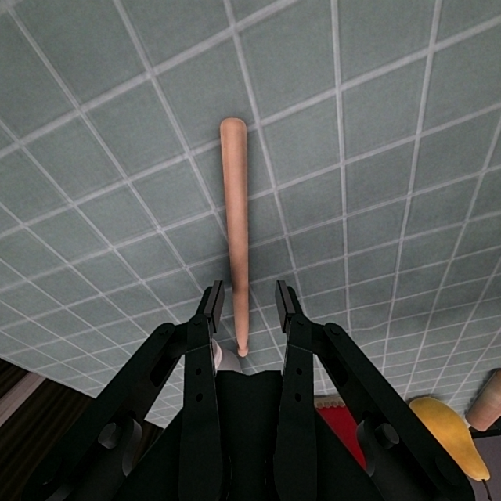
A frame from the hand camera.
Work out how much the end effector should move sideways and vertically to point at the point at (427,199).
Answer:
right by 13.9 cm; up by 7.6 cm
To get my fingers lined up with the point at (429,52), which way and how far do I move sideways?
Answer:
right by 9.7 cm
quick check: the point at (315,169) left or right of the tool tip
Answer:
right
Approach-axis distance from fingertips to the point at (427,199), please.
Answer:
2.0 cm
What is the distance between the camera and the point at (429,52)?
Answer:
8.1 cm
